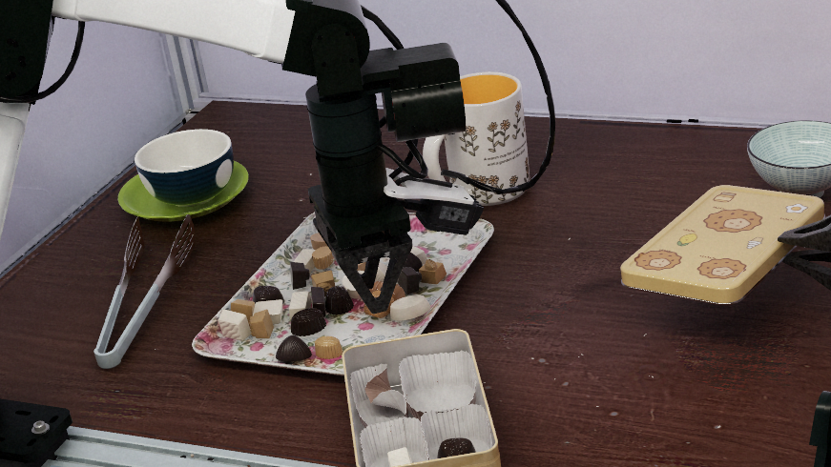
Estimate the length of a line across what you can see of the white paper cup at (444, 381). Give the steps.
True size ≈ 6.7 cm
Edge pixels: (402, 392), (474, 374)
Size in the image = √((474 - 402)² + (392 - 374)²) = 74 px
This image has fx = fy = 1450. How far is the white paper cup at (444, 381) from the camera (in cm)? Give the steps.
Distance = focal length × true size / size in the image = 1450 × 6.7 / 74 = 131.3 cm
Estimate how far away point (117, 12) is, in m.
1.10
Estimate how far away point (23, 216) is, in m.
1.71
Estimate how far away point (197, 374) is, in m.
1.38
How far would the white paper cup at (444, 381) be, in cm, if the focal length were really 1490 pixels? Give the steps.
Distance = focal length × true size / size in the image = 1490 × 6.7 / 74 = 134.9 cm
